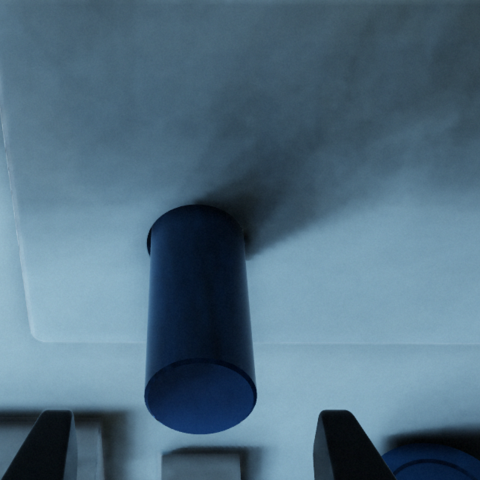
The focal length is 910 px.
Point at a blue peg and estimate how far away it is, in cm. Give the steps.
Position in the image: (201, 398)
Opposite edges: (147, 319), (250, 319)
Span in the image = 250 − 147 = 103 px
Real span ≈ 1.5 cm
Distance = focal length × real span ÷ span in the image = 910 × 1.5 ÷ 103 = 13.3 cm
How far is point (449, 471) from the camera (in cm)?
20.5
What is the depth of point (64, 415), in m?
0.12
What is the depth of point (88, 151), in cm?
14.6
